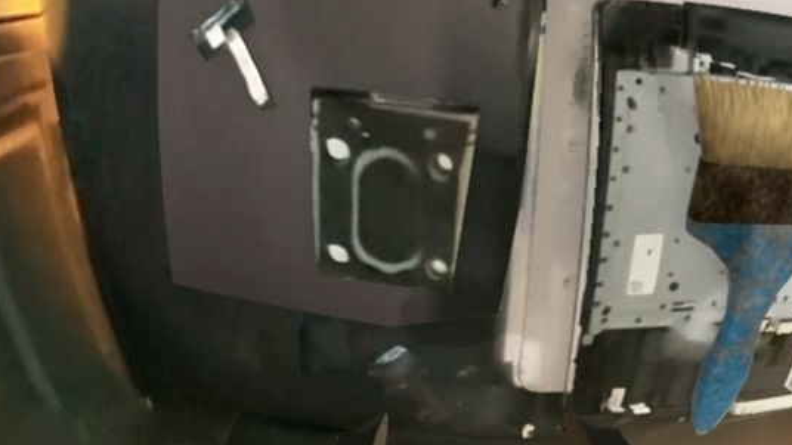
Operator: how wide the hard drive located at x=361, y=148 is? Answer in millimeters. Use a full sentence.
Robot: The width of the hard drive located at x=361, y=148 is 69 mm.
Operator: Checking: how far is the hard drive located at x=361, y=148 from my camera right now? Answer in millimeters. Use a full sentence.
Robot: The depth of the hard drive located at x=361, y=148 is 220 mm.
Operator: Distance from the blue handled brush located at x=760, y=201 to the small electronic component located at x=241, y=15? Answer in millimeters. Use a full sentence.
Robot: Taking depth into account, the small electronic component located at x=241, y=15 and the blue handled brush located at x=760, y=201 are 250 mm apart.
